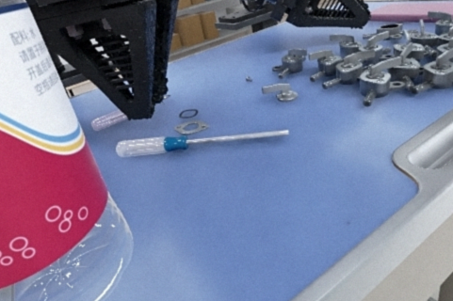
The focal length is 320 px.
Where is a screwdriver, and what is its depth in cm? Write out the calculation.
Location: (169, 147)
Edge pixels: (116, 149), (287, 132)
Span in pixels = sqrt((287 - 116)^2 + (149 - 132)^2) = 172 px
True span: about 12.5 cm
Depth = focal length * true span / span in pixels = 320 * 12.5 / 172 = 23.3 cm
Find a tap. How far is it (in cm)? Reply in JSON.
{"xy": [370, 89], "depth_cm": 24.1}
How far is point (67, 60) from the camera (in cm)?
18.6
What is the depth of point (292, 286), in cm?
12.3
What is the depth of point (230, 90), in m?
0.32
